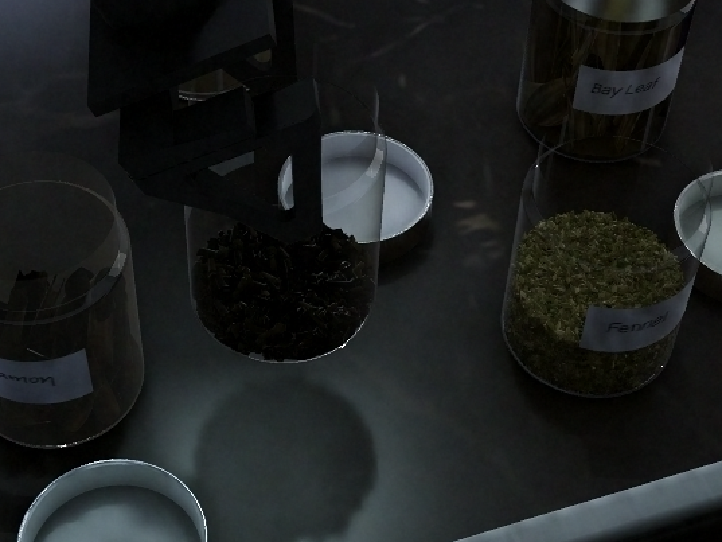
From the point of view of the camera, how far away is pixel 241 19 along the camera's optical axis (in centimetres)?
46.3

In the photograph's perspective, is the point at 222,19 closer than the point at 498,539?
No

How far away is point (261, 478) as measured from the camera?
0.64 metres

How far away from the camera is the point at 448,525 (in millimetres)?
629

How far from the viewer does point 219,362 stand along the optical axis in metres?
0.68

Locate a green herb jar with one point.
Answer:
(642,198)

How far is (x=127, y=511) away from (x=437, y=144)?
268 mm

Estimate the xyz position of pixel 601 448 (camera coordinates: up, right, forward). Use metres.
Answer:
(-0.077, 0.105, 0.658)

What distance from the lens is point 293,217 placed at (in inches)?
20.69

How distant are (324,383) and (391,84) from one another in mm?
207

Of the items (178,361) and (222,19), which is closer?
(222,19)

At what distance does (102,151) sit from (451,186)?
18.4 centimetres

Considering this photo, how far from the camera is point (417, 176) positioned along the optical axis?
2.456 ft

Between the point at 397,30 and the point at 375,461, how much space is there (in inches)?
11.46

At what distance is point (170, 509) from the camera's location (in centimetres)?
62.4

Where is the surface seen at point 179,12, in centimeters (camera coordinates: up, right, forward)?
(8.4, -5.9, 47.1)

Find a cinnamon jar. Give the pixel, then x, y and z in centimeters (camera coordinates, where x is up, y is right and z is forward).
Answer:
(22, 260), at (0.5, -15.4, 66.0)

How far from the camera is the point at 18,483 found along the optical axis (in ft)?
2.07
